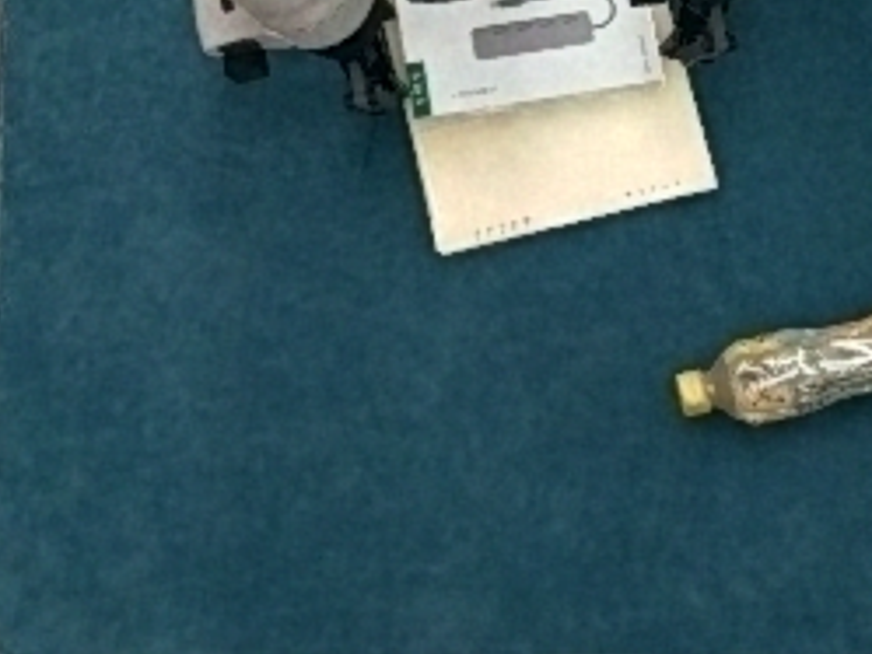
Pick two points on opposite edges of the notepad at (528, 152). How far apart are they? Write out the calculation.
True size ≈ 21.4 cm
Opposite edges: (421, 178), (696, 114)
Size in the image = sqrt((696 - 421)^2 + (178 - 114)^2) = 282 px
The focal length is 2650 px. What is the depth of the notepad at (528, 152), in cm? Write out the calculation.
Depth = focal length * true size / size in the image = 2650 * 21.4 / 282 = 201.1 cm
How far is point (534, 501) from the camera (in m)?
1.931
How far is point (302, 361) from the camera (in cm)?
198.3
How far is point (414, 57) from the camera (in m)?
2.019
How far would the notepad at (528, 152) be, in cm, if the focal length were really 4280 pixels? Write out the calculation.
Depth = focal length * true size / size in the image = 4280 * 21.4 / 282 = 324.8 cm
